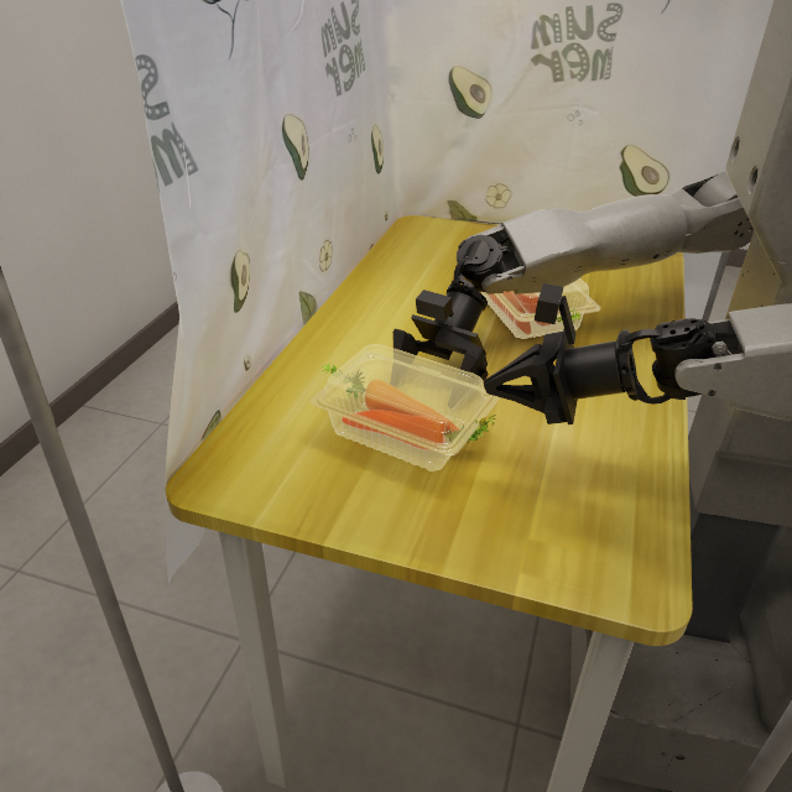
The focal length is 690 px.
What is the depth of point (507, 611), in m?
1.579
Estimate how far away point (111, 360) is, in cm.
228.4
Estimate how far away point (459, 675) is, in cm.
145.0
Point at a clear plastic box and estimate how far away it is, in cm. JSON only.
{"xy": [375, 387], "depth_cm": 86.7}
